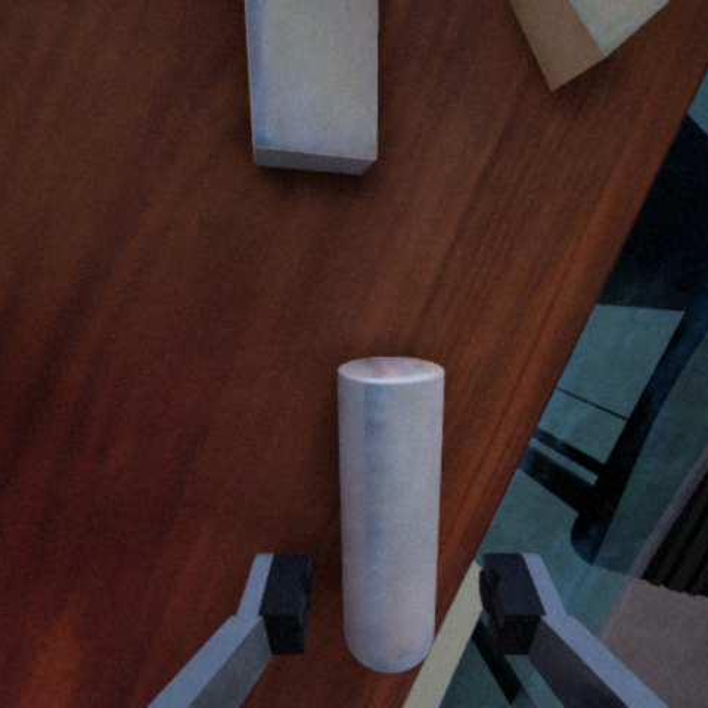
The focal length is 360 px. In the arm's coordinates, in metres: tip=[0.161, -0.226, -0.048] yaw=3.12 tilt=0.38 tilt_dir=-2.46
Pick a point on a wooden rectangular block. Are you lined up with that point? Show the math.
Wooden rectangular block: pixel (314, 65)
Spot straight below the gripper: (373, 513)
Offset right in the image ~ -0.018 m
Offset up in the image ~ 0.128 m
Image right, in the arm's axes = (cos(yaw), sin(yaw)) = (cos(3.12), sin(3.12)) = (-1.000, 0.022)
Image up, in the arm's axes = (-sin(yaw), cos(yaw)) = (-0.022, -1.000)
Move = offset right * image right + offset up * image up = -0.018 * (-1.000, 0.022) + 0.128 * (-0.022, -1.000) = (0.015, -0.128) m
Goal = tip + move = (0.161, -0.226) + (0.015, -0.128) = (0.176, -0.354) m
Distance to move = sqrt(0.015**2 + (-0.128)**2) = 0.129 m
Lined up (within 0.02 m)? 0.129 >= 0.02, so no
